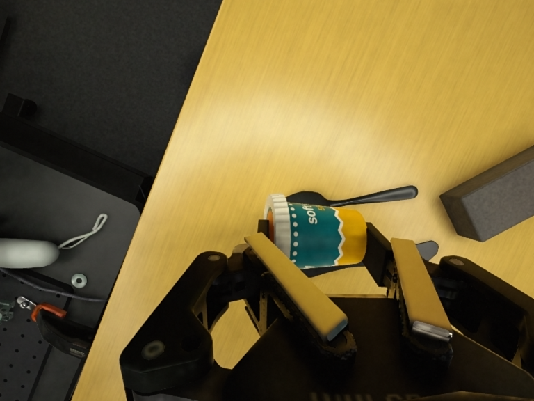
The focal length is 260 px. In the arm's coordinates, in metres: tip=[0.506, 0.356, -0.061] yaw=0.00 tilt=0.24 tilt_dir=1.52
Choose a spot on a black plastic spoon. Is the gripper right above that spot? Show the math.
Black plastic spoon: pixel (314, 196)
Going straight down, the gripper lands at: (308, 228)
Error right in the picture: about 0.021 m
Error up in the picture: about 0.017 m
Picture right, in the arm's axes = (cos(yaw), sin(yaw)) = (cos(0.00), sin(0.00)) = (1.000, 0.000)
Picture up, in the arm's axes = (-sin(yaw), cos(yaw)) = (0.000, 1.000)
Move = error right * picture right + error up * picture up = 0.021 * (1.000, 0.000) + 0.017 * (0.000, 1.000) = (0.021, 0.017) m
Target = tip + move = (0.506, 0.356) + (0.021, 0.017) = (0.527, 0.373) m
Length of the move = sqrt(0.021^2 + 0.017^2) = 0.027 m
Lined up (within 0.02 m)? 0.027 >= 0.02, so no
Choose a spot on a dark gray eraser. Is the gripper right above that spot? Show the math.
Dark gray eraser: pixel (489, 215)
Going straight down, the gripper lands at: (308, 228)
Error right in the picture: about 0.180 m
Error up in the picture: about 0.005 m
Picture right, in the arm's axes = (cos(yaw), sin(yaw)) = (cos(0.00), sin(0.00)) = (1.000, 0.000)
Picture up, in the arm's axes = (-sin(yaw), cos(yaw)) = (0.000, 1.000)
Move = error right * picture right + error up * picture up = 0.180 * (1.000, 0.000) + 0.005 * (0.000, 1.000) = (0.180, 0.005) m
Target = tip + move = (0.506, 0.356) + (0.180, 0.005) = (0.686, 0.361) m
Length of the move = sqrt(0.180^2 + 0.005^2) = 0.180 m
Lined up (within 0.02 m)? 0.180 >= 0.02, so no
